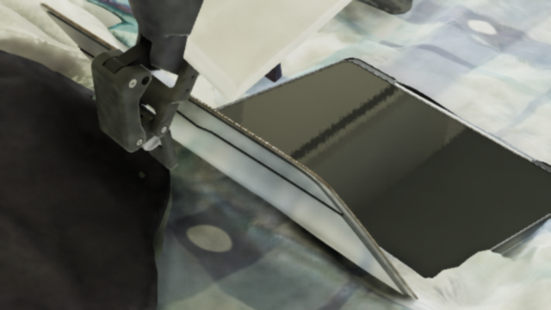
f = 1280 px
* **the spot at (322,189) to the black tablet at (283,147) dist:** 0.327 meters.
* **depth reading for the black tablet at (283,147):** 1.114 meters.
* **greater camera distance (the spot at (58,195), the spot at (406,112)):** The spot at (406,112).
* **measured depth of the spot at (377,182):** 1.088 meters.
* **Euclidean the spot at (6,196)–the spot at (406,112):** 0.447 meters.
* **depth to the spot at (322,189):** 0.789 meters.
